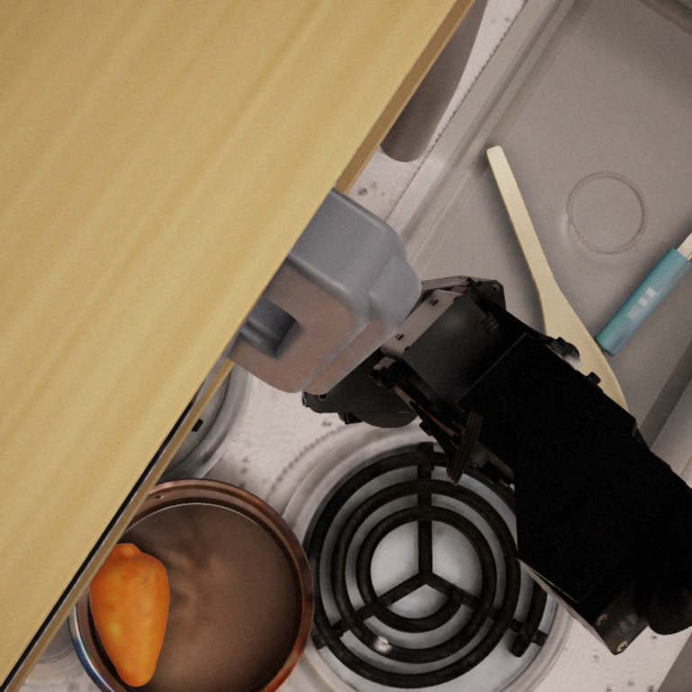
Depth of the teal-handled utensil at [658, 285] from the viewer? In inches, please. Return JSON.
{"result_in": 32.8}
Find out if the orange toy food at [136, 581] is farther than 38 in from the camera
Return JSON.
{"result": false}
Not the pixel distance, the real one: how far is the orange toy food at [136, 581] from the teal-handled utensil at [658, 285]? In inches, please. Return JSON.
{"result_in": 11.8}
